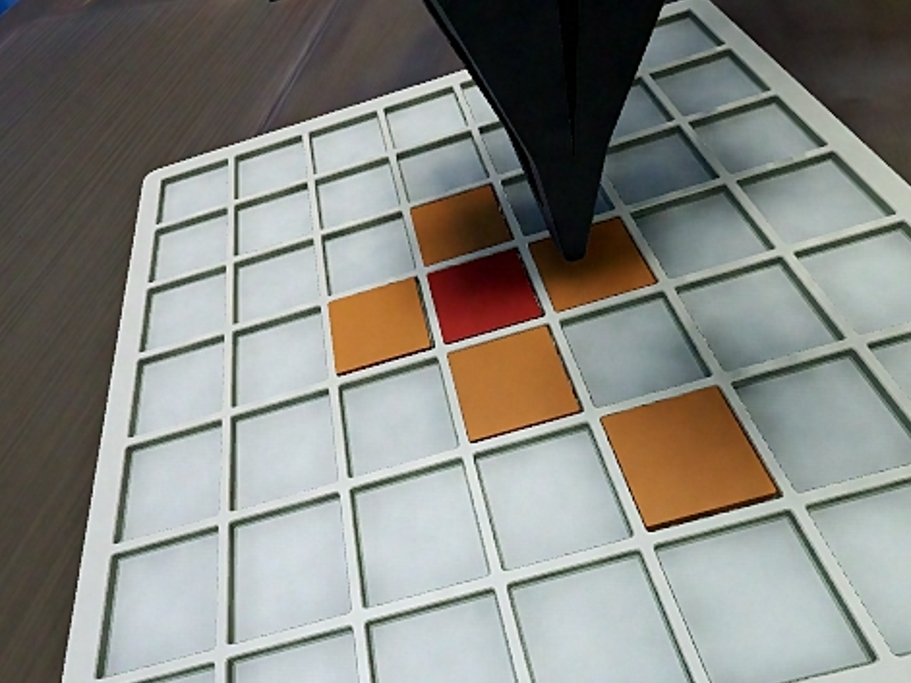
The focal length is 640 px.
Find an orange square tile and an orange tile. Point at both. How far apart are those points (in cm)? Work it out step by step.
Orange square tile: at (461, 219), depth ~ 18.7 cm
Orange tile: at (513, 387), depth ~ 14.9 cm
Offset across the image ~ 4.9 cm
Depth offset = 18.7 - 14.9 = 3.8 cm
Straight-line distance = sqrt(offset across the image**2 + depth offset**2) = sqrt(4.9**2 + 3.8**2) = 6.2 cm
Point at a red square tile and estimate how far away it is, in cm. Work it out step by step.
Pixel: (505, 295)
Edges: (435, 309), (528, 282)
Size in pixels = sqrt((528 - 435)**2 + (309 - 282)**2) = 97 px
Physical size ~ 2.5 cm
Distance from the camera = focal length * physical size / size in pixels = 640 * 2.5 / 97 = 16.5 cm
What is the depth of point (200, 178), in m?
0.238
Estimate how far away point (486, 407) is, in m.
0.148
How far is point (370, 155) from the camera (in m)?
0.222
